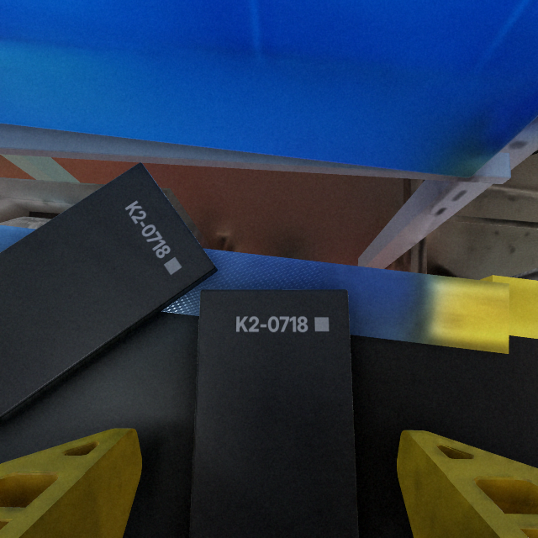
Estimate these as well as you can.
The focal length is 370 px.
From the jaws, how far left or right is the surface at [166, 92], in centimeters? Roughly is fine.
Roughly 8 cm to the left.
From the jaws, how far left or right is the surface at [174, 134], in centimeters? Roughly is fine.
Roughly 9 cm to the left.
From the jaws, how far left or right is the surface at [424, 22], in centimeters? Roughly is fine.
Roughly 8 cm to the right.
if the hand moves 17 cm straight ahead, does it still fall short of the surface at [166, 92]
yes
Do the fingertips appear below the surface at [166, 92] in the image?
Yes.
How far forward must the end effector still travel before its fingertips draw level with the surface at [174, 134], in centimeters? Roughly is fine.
Looks like 28 cm.
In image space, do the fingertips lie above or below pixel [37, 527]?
The fingertips appear above pixel [37, 527] in the picture.
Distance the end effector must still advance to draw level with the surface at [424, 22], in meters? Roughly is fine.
Around 0.16 m to go.
